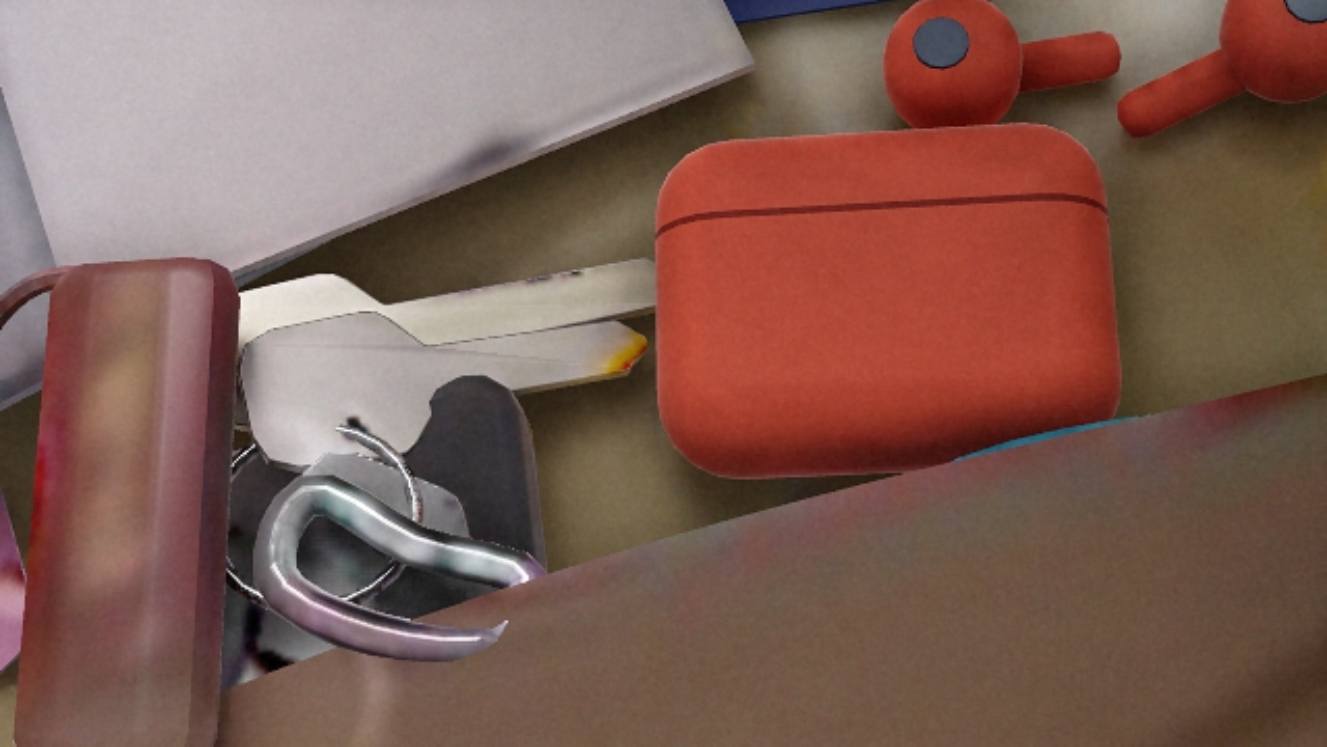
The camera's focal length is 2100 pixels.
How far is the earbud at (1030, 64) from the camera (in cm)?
27.6
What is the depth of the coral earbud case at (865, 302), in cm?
25.2
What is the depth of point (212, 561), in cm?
23.8
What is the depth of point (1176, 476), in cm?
22.9
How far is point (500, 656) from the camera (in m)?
0.234
